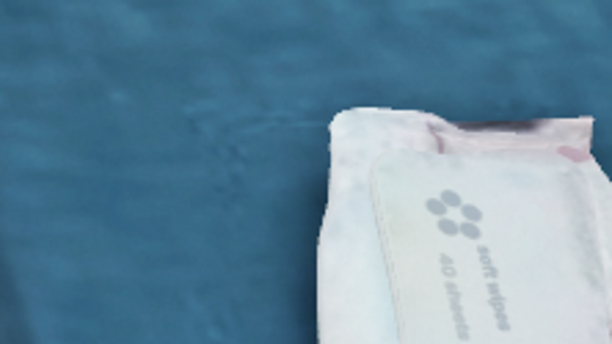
How far does the surface at (362, 158) lie from the point of view of this shot?
Answer:
4.4 ft.
More than 10 ft between the camera and the surface at (417, 232)?
Answer:
No.
Is the surface at (596, 315) more distant from the camera than 2 ft?
Answer:
Yes.
Distance between the surface at (417, 232) and the surface at (321, 147) please
Answer:
0.3 ft.
What's the camera's distance to the surface at (177, 103)?
Answer:
4.6 ft.
What's the camera's distance to the surface at (321, 147)?
Answer:
4.6 ft.
How far is it from the surface at (596, 315) over to the surface at (362, 158)?
Answer:
0.3 ft.
what depth is the surface at (285, 155) at
Answer:
4.6 ft.
